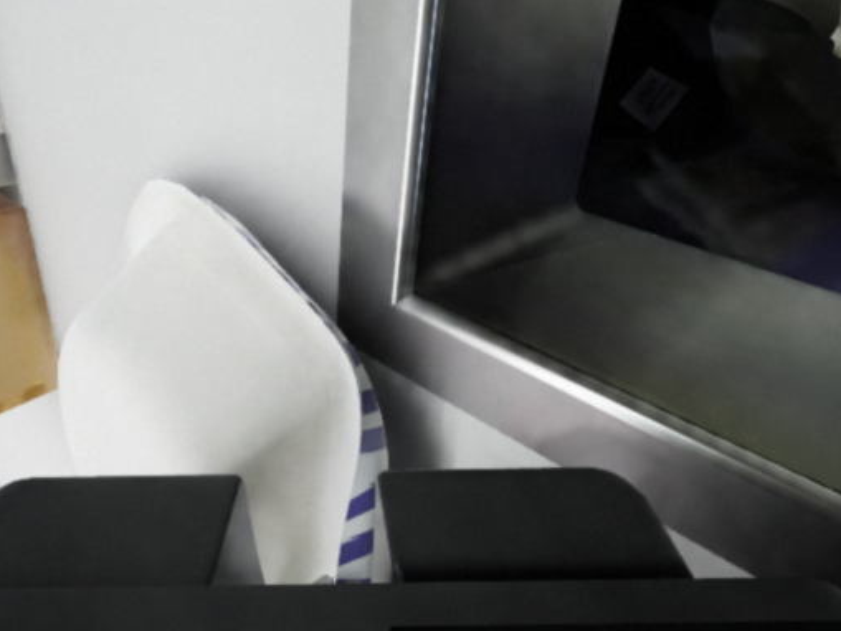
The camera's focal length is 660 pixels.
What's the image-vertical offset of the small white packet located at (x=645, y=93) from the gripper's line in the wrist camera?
Up by 69 mm.
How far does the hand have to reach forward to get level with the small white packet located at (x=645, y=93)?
282 mm.
